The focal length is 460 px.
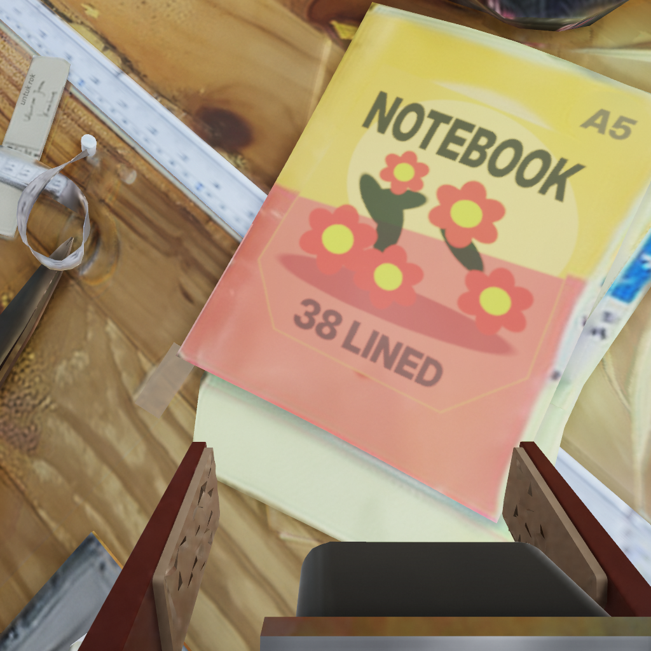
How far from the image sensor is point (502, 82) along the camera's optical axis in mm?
227

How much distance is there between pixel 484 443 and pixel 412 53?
0.194 m

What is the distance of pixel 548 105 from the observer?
222 millimetres

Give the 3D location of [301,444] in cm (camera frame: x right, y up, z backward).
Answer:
(-1.1, -5.5, -21.5)

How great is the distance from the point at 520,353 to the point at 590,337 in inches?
1.32

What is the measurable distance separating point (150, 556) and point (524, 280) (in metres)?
0.184

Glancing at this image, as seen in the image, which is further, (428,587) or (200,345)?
(200,345)

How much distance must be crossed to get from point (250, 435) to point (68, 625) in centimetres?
12.2

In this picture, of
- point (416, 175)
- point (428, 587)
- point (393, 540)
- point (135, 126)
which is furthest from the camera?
point (135, 126)

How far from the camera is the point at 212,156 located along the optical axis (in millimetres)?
249

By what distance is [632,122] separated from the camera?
0.216 meters

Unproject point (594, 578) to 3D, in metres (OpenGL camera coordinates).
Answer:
(0.048, -0.045, -0.082)

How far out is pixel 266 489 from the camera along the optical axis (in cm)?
21.3

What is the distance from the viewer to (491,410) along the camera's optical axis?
0.657 ft

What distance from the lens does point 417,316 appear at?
21.2cm

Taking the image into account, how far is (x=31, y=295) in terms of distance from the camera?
0.799ft

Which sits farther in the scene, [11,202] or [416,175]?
[11,202]
